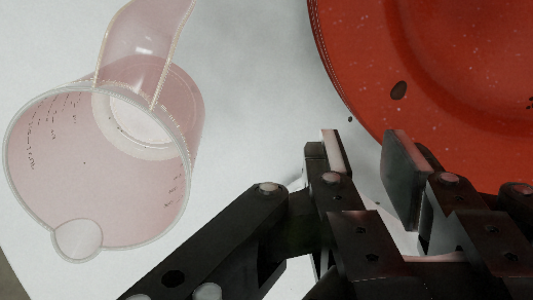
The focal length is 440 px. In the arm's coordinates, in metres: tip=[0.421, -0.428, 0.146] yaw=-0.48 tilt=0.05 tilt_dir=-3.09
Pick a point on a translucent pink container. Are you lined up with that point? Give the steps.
Translucent pink container: pixel (128, 88)
Going straight down, the gripper lands at: (340, 94)
Gap right in the image ≈ -0.096 m
Gap up in the image ≈ 0.016 m
Image right, in the arm's axes = (cos(yaw), sin(yaw)) = (cos(-0.48), sin(-0.48)) = (0.887, -0.462)
Image up, in the arm's axes = (-sin(yaw), cos(yaw)) = (0.462, 0.887)
Move = gap right × image right + gap up × image up = -0.096 × (0.887, -0.462) + 0.016 × (0.462, 0.887) = (-0.078, 0.059) m
Target = tip + move = (0.421, -0.428) + (-0.078, 0.059) = (0.343, -0.369) m
Length of the move = √((-0.078)² + 0.059²) = 0.098 m
Lined up (within 0.02 m)? 0.098 ≥ 0.02, so no
